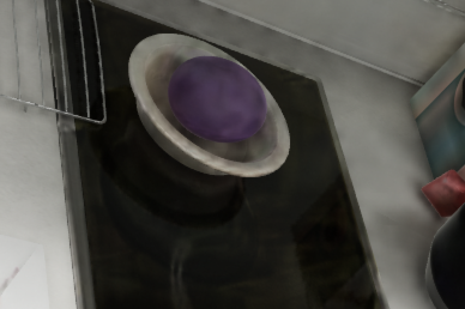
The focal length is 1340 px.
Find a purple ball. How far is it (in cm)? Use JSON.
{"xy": [224, 89], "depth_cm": 112.3}
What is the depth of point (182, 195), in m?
1.10
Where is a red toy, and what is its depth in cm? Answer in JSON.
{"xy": [447, 185], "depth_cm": 131.3}
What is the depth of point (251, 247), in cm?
110.9
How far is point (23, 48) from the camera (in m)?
1.10
